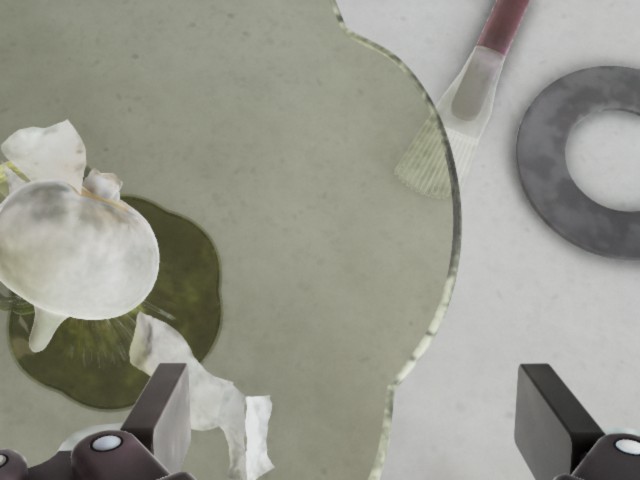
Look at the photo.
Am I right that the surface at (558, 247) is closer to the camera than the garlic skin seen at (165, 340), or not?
No

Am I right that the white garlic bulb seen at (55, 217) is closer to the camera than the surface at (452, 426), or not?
Yes

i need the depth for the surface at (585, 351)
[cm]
35.5 cm

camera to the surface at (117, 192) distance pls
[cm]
22.5 cm

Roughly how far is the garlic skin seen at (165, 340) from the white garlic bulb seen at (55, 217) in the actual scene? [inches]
2.3 in

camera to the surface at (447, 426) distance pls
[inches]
13.6 in

